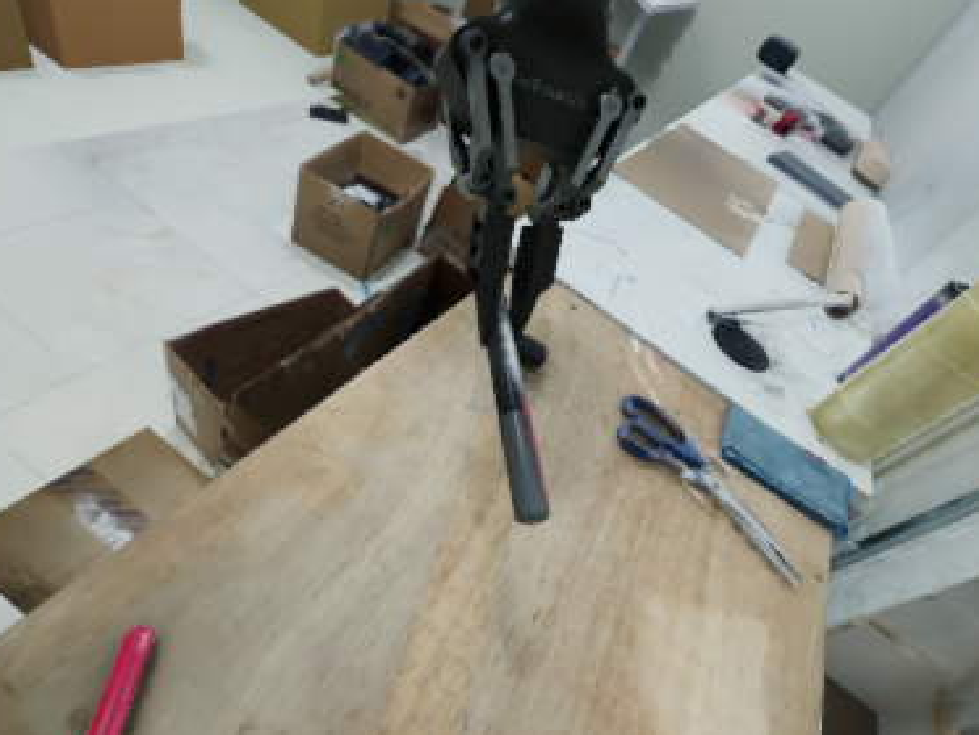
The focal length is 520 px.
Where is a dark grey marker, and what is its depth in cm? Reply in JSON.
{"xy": [507, 368], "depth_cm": 24.0}
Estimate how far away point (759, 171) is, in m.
1.255
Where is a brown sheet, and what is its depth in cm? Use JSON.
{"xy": [709, 177], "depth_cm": 108.9}
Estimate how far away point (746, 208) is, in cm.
105.2
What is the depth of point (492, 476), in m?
0.425
